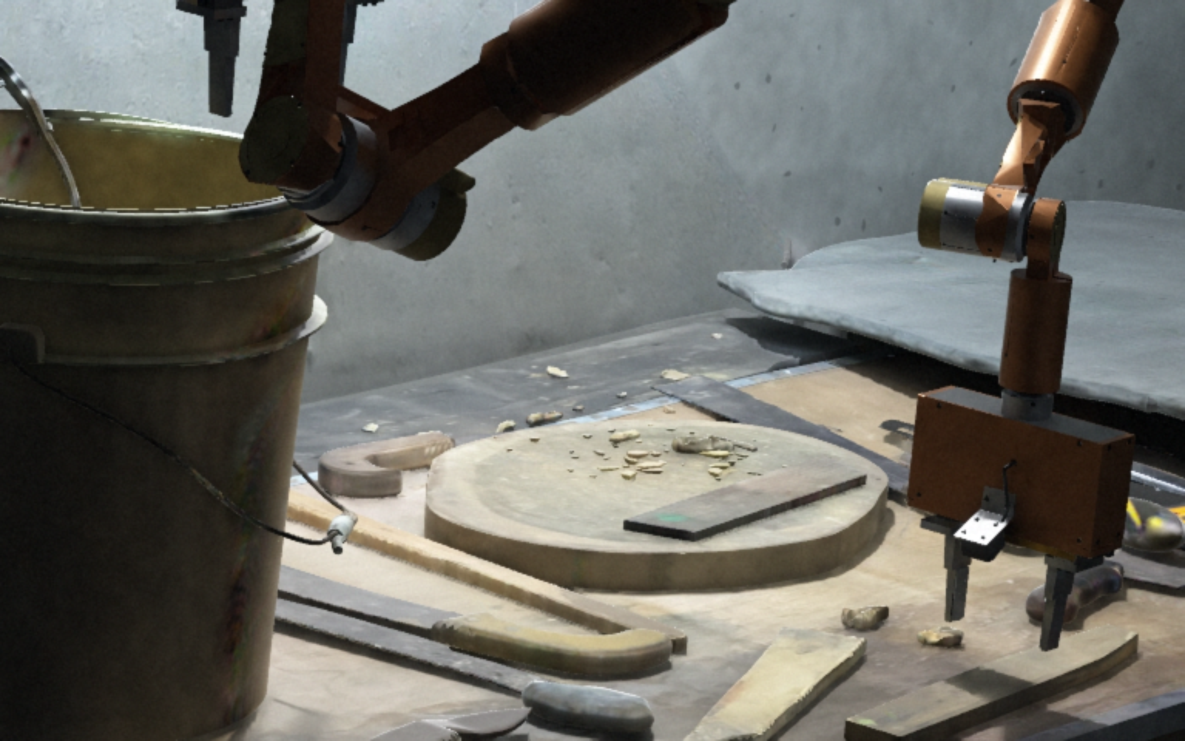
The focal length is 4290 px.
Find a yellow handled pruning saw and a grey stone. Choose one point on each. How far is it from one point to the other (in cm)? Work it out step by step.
Yellow handled pruning saw: pixel (497, 632), depth ≈ 306.8 cm
Grey stone: pixel (630, 710), depth ≈ 292.5 cm
Offset across the image ≈ 10.4 cm
Depth offset = 306.8 − 292.5 = 14.3 cm
Total distance = √(offset across the image² + depth offset²) = √(10.4² + 14.3²) = 17.7 cm
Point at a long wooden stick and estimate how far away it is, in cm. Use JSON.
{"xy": [405, 550], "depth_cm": 327.9}
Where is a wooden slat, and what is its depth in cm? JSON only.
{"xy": [744, 497], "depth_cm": 337.4}
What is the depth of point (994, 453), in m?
3.012
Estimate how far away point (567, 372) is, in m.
3.889
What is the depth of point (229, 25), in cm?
267.2
